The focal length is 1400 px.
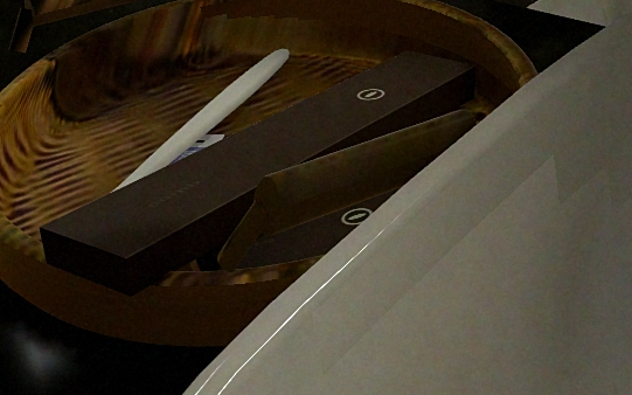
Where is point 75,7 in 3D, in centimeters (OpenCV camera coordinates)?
(-9.6, -7.6, 56.1)

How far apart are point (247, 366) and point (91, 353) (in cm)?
22.3

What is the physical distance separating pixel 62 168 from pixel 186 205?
117 mm

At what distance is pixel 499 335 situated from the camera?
0.319 meters

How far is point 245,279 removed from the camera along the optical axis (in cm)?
42.5

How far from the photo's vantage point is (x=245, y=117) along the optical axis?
564 mm

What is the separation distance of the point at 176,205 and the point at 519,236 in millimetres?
156

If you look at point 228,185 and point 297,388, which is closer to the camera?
point 297,388

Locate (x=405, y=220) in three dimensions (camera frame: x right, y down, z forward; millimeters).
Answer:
(18, 5, 281)

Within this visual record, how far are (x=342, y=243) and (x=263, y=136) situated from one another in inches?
8.77

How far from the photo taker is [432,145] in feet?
1.395

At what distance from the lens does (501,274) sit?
0.316 m

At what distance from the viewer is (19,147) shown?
21.64 inches

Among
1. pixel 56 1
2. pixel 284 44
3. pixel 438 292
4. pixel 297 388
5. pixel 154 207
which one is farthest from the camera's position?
pixel 284 44

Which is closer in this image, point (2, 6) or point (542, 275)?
point (542, 275)

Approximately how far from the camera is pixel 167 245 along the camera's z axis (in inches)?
16.87

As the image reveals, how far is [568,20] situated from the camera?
2.033 feet

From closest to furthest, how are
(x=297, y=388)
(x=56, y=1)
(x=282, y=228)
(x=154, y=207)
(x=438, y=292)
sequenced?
(x=297, y=388) < (x=438, y=292) < (x=282, y=228) < (x=154, y=207) < (x=56, y=1)

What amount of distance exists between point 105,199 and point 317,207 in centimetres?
7.8

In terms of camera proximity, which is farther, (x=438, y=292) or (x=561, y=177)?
(x=561, y=177)

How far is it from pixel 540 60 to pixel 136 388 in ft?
0.800

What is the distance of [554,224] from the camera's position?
0.330 meters

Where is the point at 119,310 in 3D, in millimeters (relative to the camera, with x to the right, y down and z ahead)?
(-62, 36, 443)
